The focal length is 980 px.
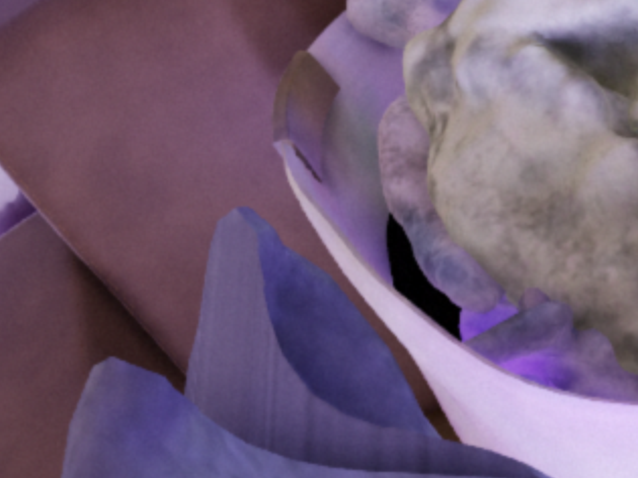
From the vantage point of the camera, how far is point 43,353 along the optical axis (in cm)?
68.8

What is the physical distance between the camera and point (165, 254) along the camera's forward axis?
0.733 metres

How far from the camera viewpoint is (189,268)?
29.05 inches

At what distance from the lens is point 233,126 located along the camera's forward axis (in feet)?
2.293

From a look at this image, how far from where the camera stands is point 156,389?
0.126m

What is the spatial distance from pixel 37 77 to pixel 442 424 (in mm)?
406

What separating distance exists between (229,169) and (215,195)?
2.2cm

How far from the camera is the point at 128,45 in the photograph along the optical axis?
68.0 cm

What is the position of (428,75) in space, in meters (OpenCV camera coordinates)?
(0.054, -0.080, 0.475)

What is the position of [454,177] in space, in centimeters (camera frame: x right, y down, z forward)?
(6.2, -2.8, 44.0)

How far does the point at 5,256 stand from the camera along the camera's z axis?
814mm

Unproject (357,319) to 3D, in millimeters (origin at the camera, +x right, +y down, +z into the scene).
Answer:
(9, 17, 217)

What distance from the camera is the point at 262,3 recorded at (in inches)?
26.57

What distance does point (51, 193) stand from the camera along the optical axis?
0.713 meters
